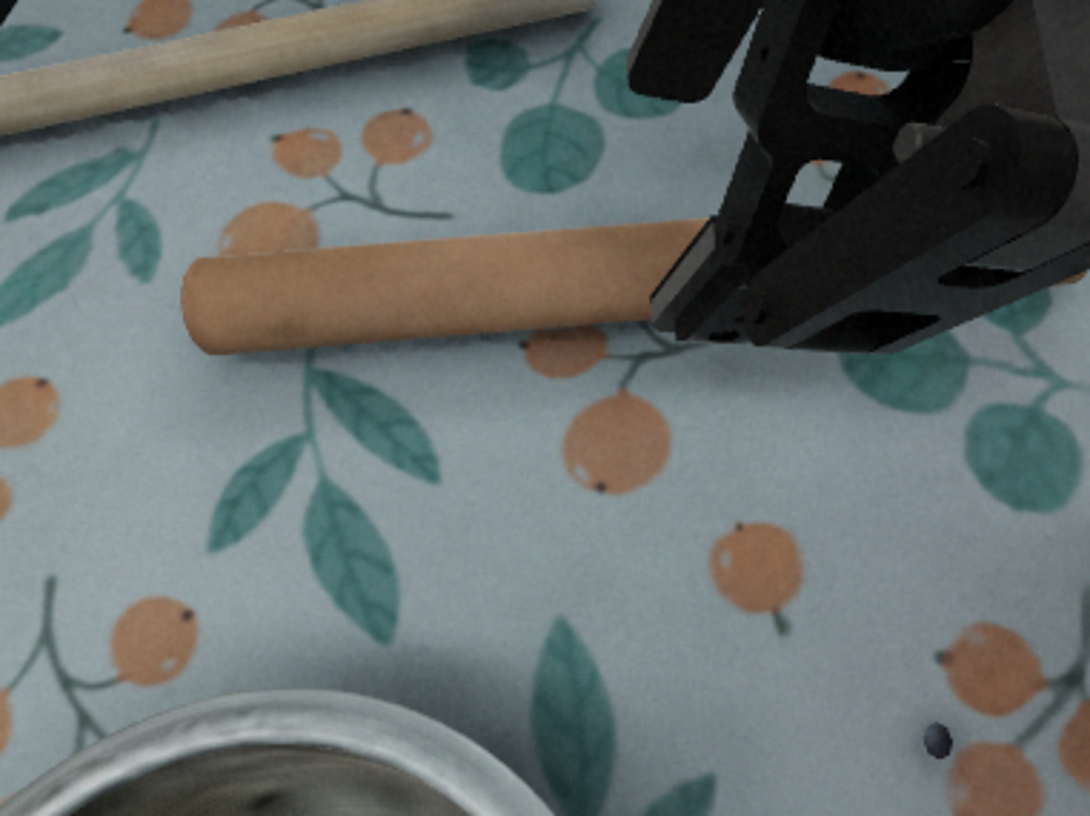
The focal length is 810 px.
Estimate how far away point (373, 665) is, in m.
0.200
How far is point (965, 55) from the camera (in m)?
0.111
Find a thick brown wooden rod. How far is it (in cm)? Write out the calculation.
Location: (321, 313)
Endpoints: (442, 237), (450, 334)
Size in pixels = √((450 - 442)² + (334 - 237)²) = 97 px
True size ≈ 2.6 cm
Depth = focal length × true size / size in pixels = 810 × 2.6 / 97 = 21.7 cm
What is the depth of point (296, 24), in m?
0.259
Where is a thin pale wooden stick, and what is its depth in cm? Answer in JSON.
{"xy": [55, 95], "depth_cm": 25.0}
